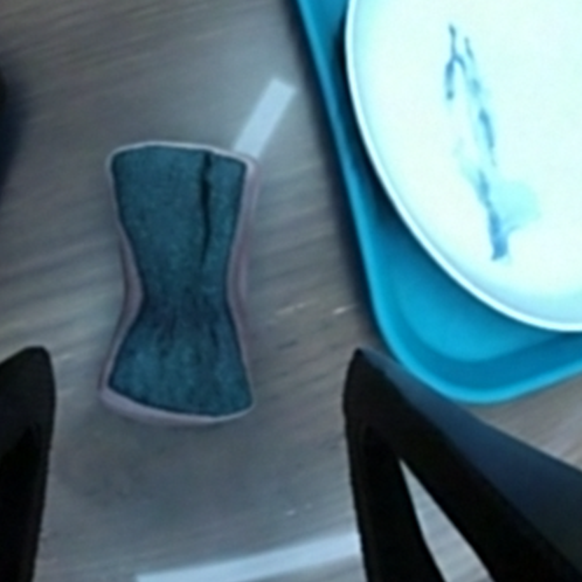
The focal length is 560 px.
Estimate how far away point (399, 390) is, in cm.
7.5
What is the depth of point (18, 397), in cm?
7.6
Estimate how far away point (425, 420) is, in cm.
6.5
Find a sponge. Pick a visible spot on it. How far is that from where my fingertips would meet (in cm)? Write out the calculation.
Where the fingertips would meet: at (200, 378), depth ~ 9.8 cm
Sponge: at (166, 357), depth ~ 17.6 cm
Forward = object depth - fingertip depth = 17.6 - 9.8 = 7.8 cm
Right of the fingertips ~ -1.3 cm
Down from the fingertips ~ 1.5 cm
Total distance = sqrt(forward**2 + right**2 + down**2) = sqrt(7.8**2 + (-1.3)**2 + 1.5**2) = 8.0 cm
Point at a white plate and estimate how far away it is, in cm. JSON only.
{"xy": [500, 126], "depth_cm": 19.6}
